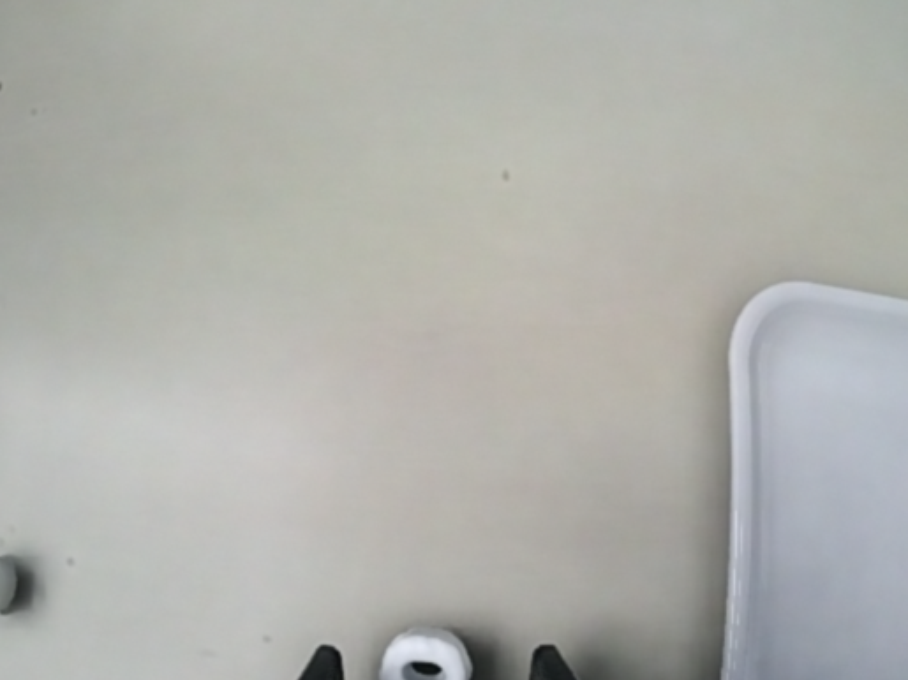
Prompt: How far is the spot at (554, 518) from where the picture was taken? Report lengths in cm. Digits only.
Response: 16.5

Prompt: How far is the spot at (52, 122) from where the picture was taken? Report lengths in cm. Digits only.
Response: 21.7

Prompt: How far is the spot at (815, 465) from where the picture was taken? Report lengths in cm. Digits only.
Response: 16.3

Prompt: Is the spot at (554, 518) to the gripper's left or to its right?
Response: right

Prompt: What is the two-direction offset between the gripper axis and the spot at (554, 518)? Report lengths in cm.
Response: right 3.1, then up 2.1

